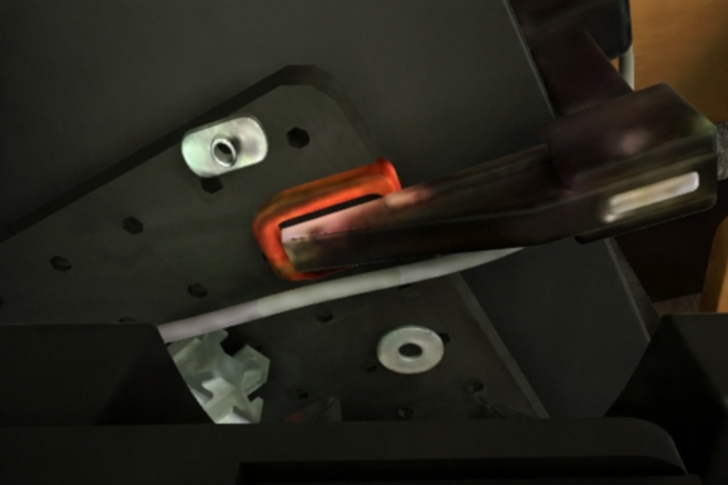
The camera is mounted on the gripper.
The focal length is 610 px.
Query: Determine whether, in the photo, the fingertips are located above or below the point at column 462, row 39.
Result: below
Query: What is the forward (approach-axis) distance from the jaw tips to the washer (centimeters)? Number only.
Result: 2.4
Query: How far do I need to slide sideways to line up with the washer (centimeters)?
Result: right 0.8
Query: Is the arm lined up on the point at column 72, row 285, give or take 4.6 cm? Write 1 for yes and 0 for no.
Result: 0
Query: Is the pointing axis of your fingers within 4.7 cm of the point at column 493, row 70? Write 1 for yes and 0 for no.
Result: 0
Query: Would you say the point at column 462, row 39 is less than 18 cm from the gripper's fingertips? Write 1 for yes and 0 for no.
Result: 1
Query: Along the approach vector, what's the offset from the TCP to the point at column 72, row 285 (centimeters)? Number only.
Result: 2.5
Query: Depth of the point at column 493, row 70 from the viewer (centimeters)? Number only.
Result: 14.6
